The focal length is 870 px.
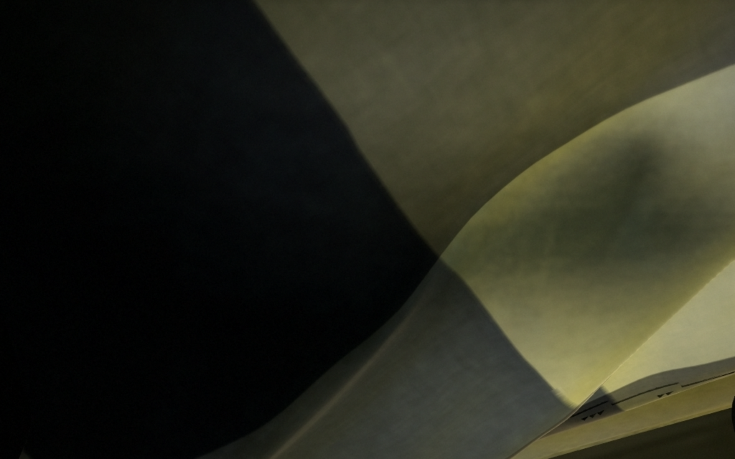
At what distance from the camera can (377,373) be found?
13.2cm

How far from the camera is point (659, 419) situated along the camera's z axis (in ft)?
4.606

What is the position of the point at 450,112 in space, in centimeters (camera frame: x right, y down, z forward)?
(0.9, -1.2, 9.1)

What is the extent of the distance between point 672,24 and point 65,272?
0.235ft

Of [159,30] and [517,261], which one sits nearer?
[159,30]

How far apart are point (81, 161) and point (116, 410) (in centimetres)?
3.7

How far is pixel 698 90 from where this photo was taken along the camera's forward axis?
10.1 cm

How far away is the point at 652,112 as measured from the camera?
0.341 feet

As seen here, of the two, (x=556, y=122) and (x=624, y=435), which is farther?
(x=624, y=435)

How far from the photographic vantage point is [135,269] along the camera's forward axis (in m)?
0.097

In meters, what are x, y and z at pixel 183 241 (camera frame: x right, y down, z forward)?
(-0.020, 0.001, 0.096)

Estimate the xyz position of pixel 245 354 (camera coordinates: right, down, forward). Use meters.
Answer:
(-0.015, 0.015, 0.105)

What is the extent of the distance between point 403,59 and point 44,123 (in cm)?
3.5

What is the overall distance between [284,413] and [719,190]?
0.205 feet

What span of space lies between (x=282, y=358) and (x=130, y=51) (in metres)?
0.042

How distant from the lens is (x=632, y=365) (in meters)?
0.212

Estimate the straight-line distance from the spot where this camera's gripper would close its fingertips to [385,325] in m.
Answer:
0.022

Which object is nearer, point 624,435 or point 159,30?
point 159,30

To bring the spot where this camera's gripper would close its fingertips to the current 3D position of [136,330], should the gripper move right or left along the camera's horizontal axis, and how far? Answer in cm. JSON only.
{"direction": "left", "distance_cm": 2.8}

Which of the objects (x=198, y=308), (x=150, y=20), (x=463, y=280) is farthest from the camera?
(x=463, y=280)

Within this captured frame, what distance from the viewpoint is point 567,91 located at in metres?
0.095

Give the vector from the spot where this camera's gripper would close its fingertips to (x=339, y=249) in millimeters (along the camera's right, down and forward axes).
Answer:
(-4, -4, 12)

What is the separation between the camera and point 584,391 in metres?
0.149

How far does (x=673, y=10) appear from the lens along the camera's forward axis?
0.093 meters

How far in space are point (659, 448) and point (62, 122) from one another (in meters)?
1.442

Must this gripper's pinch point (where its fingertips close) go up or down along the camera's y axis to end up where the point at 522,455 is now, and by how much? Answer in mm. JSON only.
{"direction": "down", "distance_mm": 376}

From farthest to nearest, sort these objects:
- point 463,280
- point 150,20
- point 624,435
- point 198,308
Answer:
point 624,435
point 463,280
point 198,308
point 150,20
